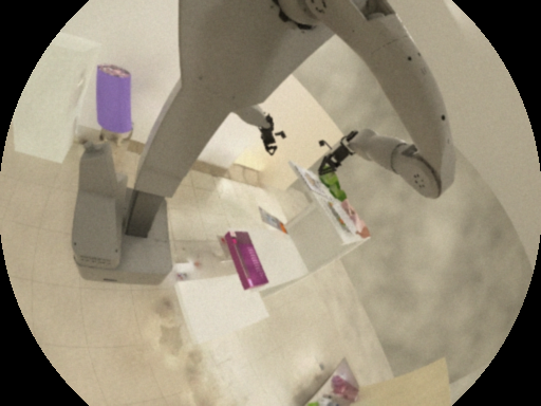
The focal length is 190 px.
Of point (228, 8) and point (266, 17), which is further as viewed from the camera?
point (266, 17)

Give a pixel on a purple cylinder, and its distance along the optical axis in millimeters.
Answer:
(117, 97), 814 millimeters

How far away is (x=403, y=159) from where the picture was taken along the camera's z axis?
0.37 metres

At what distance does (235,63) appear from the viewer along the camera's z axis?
35.4 cm

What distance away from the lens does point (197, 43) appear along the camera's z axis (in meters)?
0.28

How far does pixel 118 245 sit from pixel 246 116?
79.6 centimetres

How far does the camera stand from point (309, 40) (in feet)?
1.15

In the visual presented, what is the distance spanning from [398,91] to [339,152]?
50.7 centimetres

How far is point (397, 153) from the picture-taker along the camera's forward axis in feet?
1.30

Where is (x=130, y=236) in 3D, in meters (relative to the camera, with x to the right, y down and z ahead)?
(-0.677, 0.161, 0.721)

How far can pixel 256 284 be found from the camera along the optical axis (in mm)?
750

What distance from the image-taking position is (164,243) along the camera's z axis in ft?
2.77

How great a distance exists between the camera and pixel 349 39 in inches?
8.77

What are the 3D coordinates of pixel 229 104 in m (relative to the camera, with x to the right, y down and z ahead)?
(-0.107, -0.260, 0.440)

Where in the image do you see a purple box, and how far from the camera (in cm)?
(244,257), 81.4 cm

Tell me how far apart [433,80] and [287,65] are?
1.155 feet

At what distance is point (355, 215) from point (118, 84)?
5.263 feet

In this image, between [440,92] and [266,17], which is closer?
[440,92]
